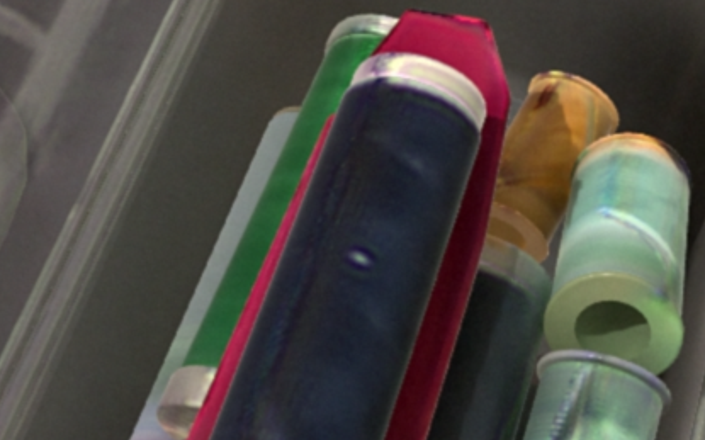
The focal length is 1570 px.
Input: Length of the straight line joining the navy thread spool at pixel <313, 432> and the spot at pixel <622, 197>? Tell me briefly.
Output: About 2.4 inches apart.
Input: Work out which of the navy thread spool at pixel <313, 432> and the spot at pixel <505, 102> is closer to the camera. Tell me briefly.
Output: The navy thread spool at pixel <313, 432> sits closer.
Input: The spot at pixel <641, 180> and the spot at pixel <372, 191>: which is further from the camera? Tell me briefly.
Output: The spot at pixel <641, 180>, by depth.
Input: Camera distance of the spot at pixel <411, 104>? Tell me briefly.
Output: About 6.8 inches.
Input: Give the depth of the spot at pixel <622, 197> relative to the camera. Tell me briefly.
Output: 7.7 inches, roughly.
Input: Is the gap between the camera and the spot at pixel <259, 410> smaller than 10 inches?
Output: yes
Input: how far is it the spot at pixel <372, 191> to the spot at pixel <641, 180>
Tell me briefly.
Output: About 1.9 inches apart.
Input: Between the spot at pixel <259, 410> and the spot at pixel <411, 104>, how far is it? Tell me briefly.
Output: 1.5 inches
